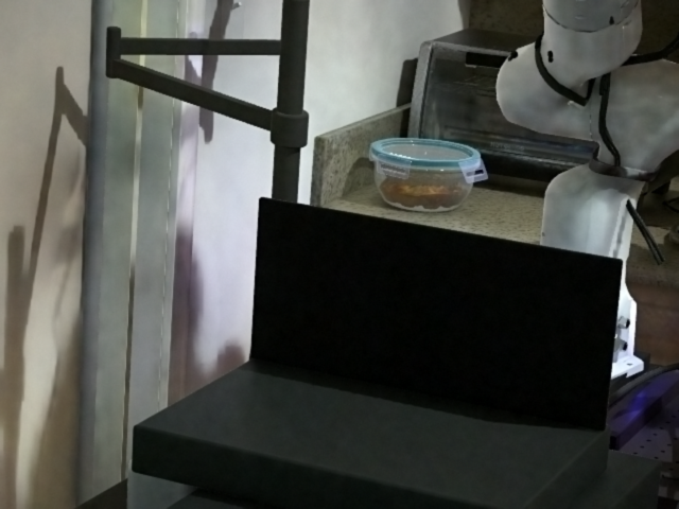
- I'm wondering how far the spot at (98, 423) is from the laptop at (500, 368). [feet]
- 2.7 ft.
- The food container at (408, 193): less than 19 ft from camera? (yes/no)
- Yes.
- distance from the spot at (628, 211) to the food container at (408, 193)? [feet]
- 1.9 ft.
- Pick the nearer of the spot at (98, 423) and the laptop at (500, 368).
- The laptop at (500, 368).
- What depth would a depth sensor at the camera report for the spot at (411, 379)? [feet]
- 7.1 ft.
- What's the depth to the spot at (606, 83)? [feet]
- 8.0 ft.
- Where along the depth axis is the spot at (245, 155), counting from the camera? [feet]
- 9.3 ft.
